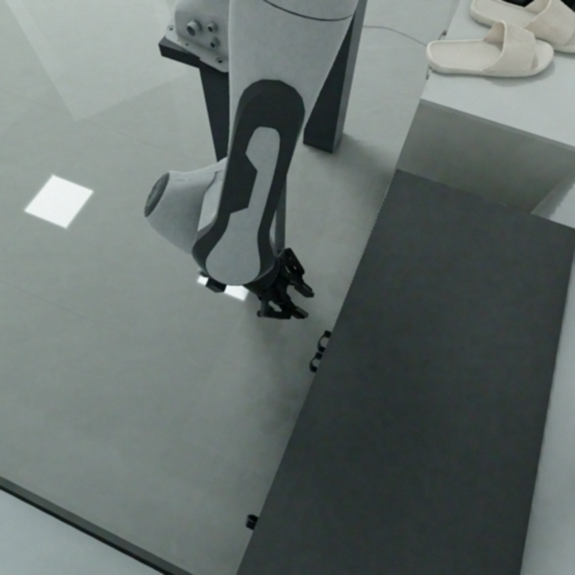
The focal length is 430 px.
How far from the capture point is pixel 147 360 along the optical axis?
1.501m

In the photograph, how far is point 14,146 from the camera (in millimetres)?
1873

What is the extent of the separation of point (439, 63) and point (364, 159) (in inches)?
41.11

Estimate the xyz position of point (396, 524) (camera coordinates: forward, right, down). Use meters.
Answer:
(0.535, 0.136, 0.295)

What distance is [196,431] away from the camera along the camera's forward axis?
1.409 meters

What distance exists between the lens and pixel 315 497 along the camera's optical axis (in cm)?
54.5

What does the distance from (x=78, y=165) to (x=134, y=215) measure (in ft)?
1.222

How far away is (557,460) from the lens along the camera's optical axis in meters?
0.537

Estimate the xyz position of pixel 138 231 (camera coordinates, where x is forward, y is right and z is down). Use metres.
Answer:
(1.711, -0.595, -0.222)

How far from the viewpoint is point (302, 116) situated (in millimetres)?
390

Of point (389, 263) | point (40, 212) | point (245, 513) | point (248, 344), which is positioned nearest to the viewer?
point (389, 263)

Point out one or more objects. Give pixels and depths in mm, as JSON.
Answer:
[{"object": "white slipper", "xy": [527, 59], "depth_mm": 829}]

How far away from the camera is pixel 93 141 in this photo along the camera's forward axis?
6.211ft

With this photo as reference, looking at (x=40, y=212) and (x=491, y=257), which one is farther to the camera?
(x=40, y=212)

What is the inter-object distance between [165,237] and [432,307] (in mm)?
406

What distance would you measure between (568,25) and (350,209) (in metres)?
0.986

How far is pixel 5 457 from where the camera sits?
136.5cm

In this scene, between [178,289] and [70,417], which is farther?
[178,289]
